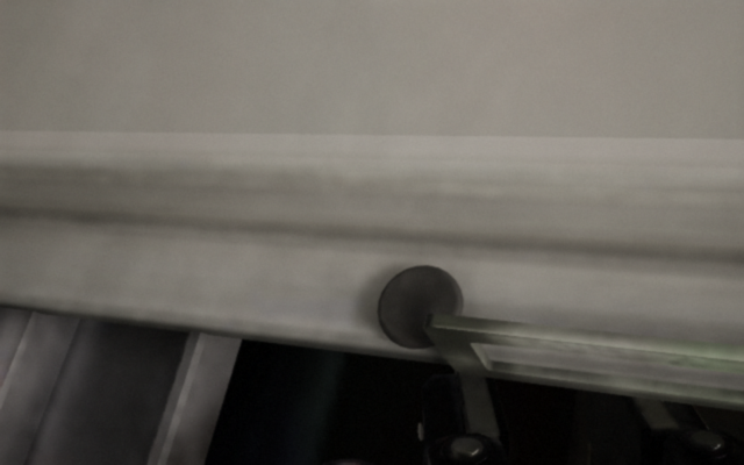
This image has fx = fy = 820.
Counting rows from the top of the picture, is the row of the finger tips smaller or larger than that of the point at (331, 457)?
Smaller.
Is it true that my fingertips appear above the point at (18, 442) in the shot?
Yes.
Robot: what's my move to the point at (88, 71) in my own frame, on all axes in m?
Left 0.089 m, then up 0.063 m, then forward 0.007 m.
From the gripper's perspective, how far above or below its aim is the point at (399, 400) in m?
Down 0.062 m.
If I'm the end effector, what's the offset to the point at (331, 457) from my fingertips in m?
Left 0.047 m, then down 0.054 m, then forward 0.062 m.
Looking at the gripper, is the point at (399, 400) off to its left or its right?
Left.
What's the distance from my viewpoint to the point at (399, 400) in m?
0.295 m.
